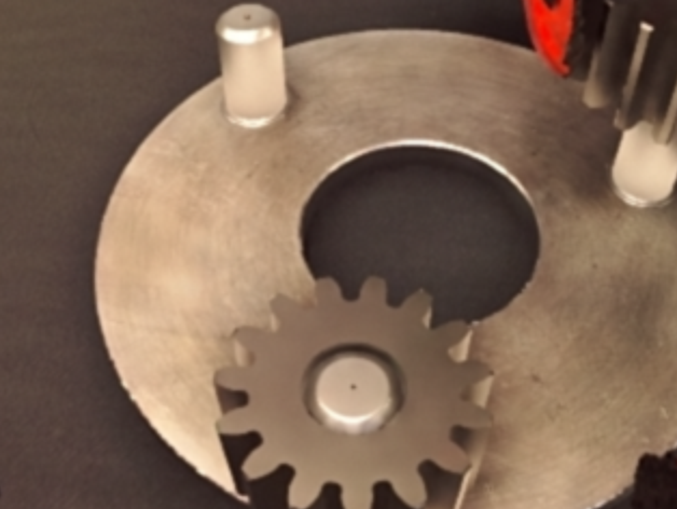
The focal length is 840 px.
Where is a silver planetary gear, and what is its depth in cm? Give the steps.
Pixel: (257, 395)
Opposite edges: (216, 423), (493, 423)
Span in pixels = 493 - 216 = 277 px
Physical span: about 4.0 cm
Distance from the camera = focal length * physical span / span in pixels = 840 * 4.0 / 277 = 12.1 cm
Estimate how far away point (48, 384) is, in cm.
15.8
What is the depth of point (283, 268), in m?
0.17
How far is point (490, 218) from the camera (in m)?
0.19
